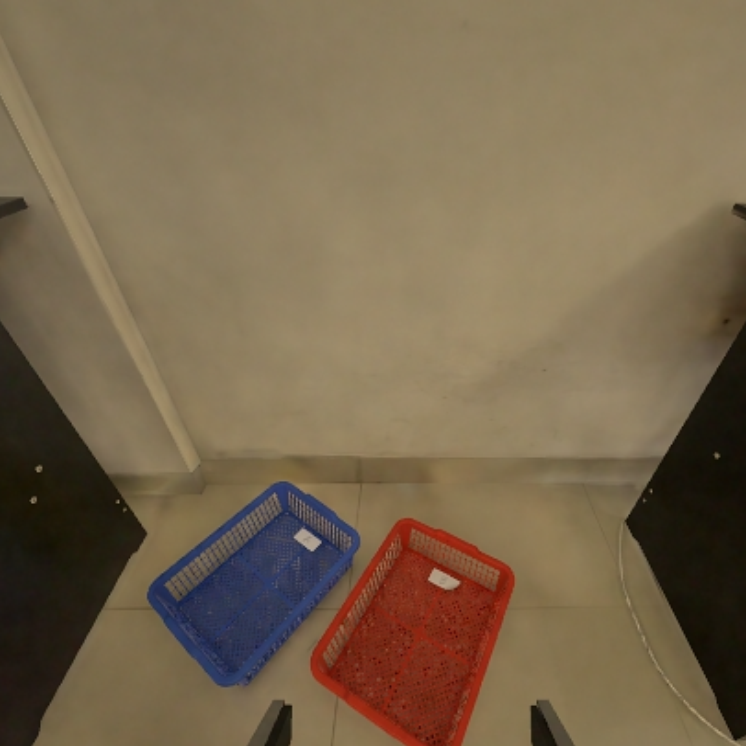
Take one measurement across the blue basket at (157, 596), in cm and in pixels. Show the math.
Real span ≈ 26.6 cm
Opposite edges: (212, 533), (302, 622)
Apparent span = sqrt((302 - 212)^2 + (622 - 533)^2) = 127 px
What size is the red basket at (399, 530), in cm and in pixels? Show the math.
Real span ≈ 34.1 cm
Opposite edges: (373, 721), (481, 553)
Apparent span = sqrt((481 - 373)^2 + (721 - 553)^2) = 200 px
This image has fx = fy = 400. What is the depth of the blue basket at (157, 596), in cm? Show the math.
Distance = focal length * real span / apparent span = 400 * 26.6 / 127 = 83.8 cm
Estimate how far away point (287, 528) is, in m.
0.968
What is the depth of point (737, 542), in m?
0.670
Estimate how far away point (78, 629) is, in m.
0.749
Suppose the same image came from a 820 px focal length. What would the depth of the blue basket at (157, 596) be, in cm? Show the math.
Distance = focal length * real span / apparent span = 820 * 26.6 / 127 = 171.7 cm
